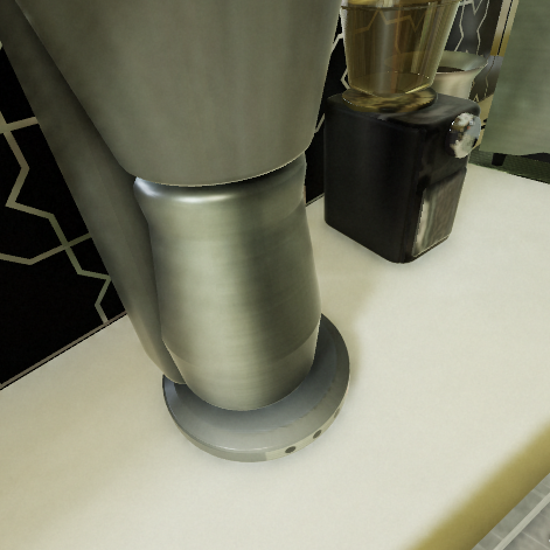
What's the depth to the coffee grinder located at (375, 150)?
It's 40.0 cm away.

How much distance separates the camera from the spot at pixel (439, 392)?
32.9 cm from the camera.

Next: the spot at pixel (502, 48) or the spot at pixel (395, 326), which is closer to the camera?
The spot at pixel (395, 326), by the look of it.

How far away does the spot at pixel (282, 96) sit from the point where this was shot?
It's 15.5 cm away.

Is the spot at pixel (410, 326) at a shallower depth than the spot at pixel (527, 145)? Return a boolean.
true

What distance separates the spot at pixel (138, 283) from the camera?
Looks like 24.4 cm.

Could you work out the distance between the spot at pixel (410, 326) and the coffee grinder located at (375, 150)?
Somewhere around 18.9 cm.

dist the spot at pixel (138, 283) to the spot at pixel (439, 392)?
I'd say 26.3 cm.

